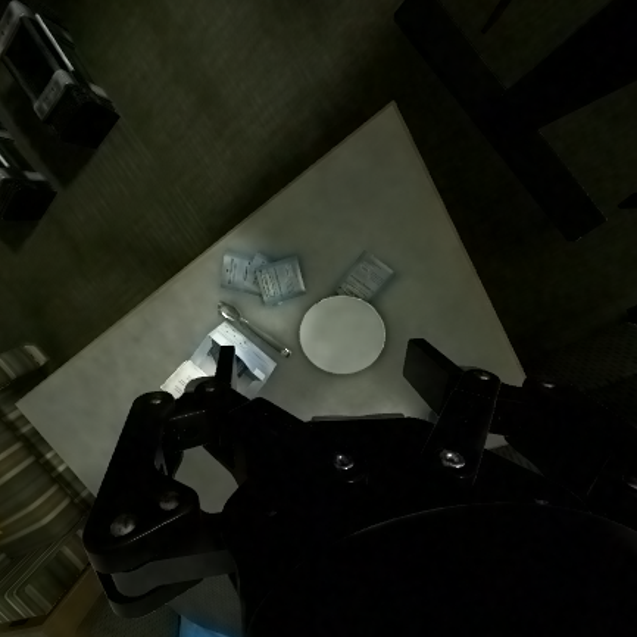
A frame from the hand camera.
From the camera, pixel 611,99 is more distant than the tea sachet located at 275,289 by 31.5 cm.
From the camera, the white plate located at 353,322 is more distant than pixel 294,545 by 49.9 cm.
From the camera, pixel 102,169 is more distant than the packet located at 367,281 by 44.7 cm.
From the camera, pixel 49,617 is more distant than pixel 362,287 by 21.1 cm.
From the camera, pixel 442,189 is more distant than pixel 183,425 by 83.3 cm.
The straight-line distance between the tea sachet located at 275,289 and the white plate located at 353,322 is 14.4 cm.
